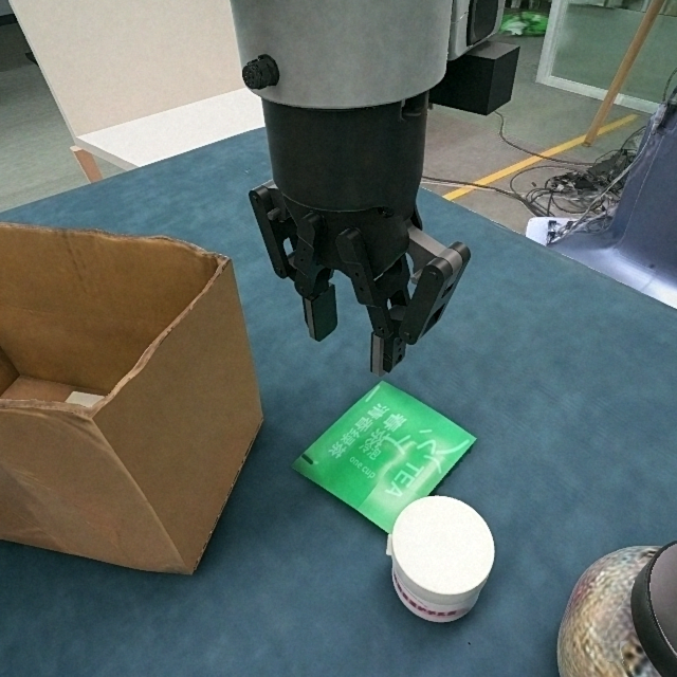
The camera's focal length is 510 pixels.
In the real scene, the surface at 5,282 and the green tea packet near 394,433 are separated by 0.29 m, point to point.
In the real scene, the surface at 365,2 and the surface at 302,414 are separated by 0.29 m, point to point.
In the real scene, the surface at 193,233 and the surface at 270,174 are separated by 0.16 m, point to point.
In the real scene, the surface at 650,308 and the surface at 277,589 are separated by 0.40 m, point to point.
